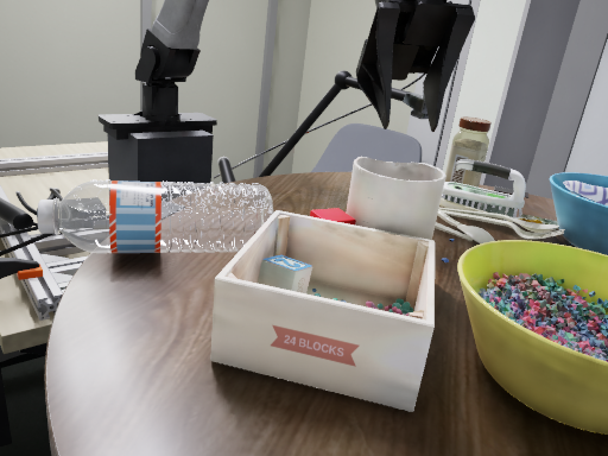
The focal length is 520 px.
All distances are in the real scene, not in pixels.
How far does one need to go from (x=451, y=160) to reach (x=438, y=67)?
0.696 ft

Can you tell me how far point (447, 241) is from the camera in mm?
577

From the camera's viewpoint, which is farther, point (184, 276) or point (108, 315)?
point (184, 276)

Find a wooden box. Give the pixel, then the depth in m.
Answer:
[336,355], 0.309 m

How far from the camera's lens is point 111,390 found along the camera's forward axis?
30.1 centimetres

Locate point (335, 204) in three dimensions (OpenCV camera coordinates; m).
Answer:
(0.039, -0.029, 0.649)

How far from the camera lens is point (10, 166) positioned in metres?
1.32

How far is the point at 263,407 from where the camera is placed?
302 millimetres

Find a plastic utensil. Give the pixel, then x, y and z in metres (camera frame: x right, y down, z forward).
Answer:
[527, 235], at (0.268, 0.009, 0.619)

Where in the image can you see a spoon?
[473,232]

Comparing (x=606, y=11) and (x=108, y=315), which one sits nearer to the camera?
(x=108, y=315)

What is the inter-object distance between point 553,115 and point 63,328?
2150 millimetres

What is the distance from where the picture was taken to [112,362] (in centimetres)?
32.3

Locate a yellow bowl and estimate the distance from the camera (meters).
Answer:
[524,353], 0.295 meters

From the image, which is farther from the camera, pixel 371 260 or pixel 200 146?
pixel 200 146

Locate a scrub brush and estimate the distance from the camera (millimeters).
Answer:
(475, 195), 662 millimeters

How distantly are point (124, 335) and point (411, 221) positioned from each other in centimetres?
23.4

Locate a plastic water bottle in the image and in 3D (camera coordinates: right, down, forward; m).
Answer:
(192, 220), at (-0.095, -0.007, 0.442)

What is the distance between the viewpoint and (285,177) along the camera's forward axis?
0.73 metres

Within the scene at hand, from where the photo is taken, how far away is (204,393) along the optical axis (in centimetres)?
30.7

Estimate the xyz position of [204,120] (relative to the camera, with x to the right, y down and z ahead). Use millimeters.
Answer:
(-182, -197, 948)

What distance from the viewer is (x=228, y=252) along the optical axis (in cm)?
48.8

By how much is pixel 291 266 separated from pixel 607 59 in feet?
6.52
